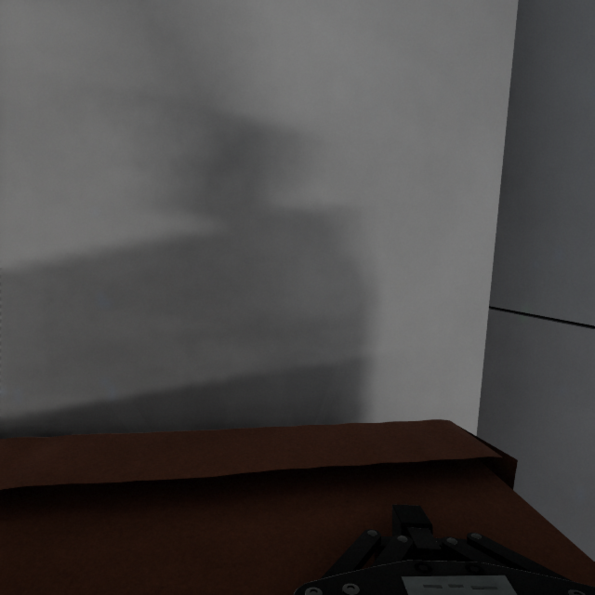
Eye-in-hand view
the point at <249, 410> vs the point at <553, 41> closest: point at <249, 410>
the point at <527, 492> vs the point at <45, 499> closest: point at <45, 499>
the point at <540, 133> vs the point at <82, 534> closest: point at <82, 534>
straight-line distance the point at <249, 410> to the point at <553, 41> (mm): 455
est. distance the point at <527, 492> to the point at <403, 499> (mm): 419
